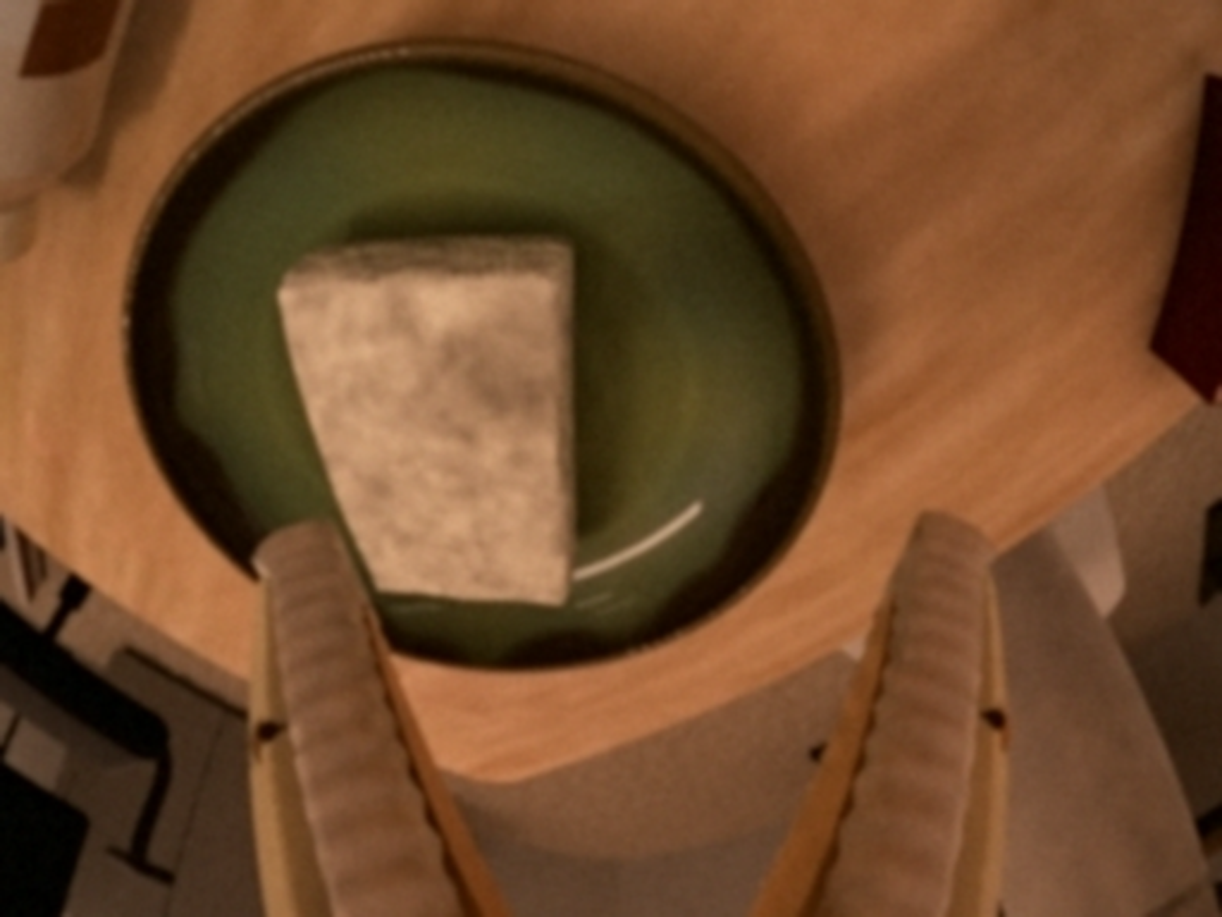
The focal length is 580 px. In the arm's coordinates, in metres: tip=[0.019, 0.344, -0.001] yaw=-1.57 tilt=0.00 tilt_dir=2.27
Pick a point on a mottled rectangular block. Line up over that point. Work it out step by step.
Mottled rectangular block: at (466, 337)
Going straight down, the gripper lands at: (622, 367)
Gap right in the image ≈ -0.034 m
Gap up in the image ≈ 0.026 m
Image right, in the arm's axes = (cos(yaw), sin(yaw)) = (cos(-1.57), sin(-1.57)) = (0.001, -1.000)
Image up, in the arm's axes = (-sin(yaw), cos(yaw)) = (1.000, 0.001)
Move = gap right × image right + gap up × image up = -0.034 × (0.001, -1.000) + 0.026 × (1.000, 0.001) = (0.026, 0.034) m
Goal = tip + move = (0.019, 0.344) + (0.026, 0.034) = (0.045, 0.378) m
Length of the move = √(0.026² + 0.034²) = 0.043 m
Lined up already (within 0.02 m)? 0.043 ≥ 0.02, so no
